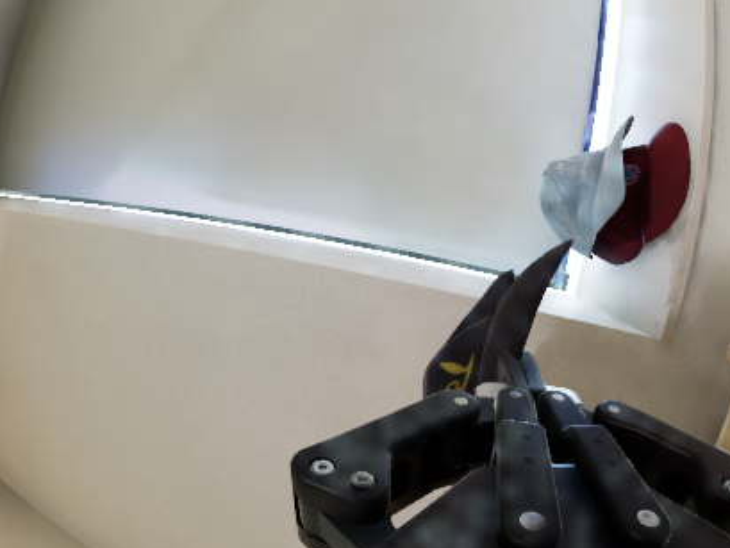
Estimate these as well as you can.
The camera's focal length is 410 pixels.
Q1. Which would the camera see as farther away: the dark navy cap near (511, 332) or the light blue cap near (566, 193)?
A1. The light blue cap.

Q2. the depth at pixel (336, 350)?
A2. 0.499 meters.

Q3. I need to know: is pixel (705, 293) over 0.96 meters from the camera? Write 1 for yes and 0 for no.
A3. 0

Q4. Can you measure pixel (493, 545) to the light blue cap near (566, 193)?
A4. 0.582 meters.

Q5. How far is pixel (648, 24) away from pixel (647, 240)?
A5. 0.453 meters.

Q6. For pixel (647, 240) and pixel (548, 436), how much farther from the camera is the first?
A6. 0.356 meters.

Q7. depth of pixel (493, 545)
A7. 0.059 meters.

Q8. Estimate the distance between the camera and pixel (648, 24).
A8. 0.529 meters.

